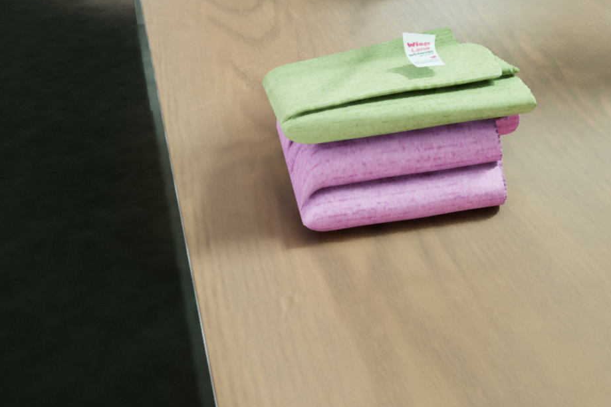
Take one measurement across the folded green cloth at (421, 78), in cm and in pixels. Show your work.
True size ~ 15.3 cm
Opposite edges: (270, 101), (513, 65)
Apparent size = sqrt((513 - 270)**2 + (101 - 65)**2) = 246 px
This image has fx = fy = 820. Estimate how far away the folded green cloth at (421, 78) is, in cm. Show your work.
Depth = focal length * true size / apparent size = 820 * 15.3 / 246 = 51.0 cm
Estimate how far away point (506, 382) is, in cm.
39.9
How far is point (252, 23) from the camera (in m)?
0.84
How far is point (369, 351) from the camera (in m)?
0.42
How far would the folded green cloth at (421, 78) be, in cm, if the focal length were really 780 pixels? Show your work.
Depth = focal length * true size / apparent size = 780 * 15.3 / 246 = 48.5 cm
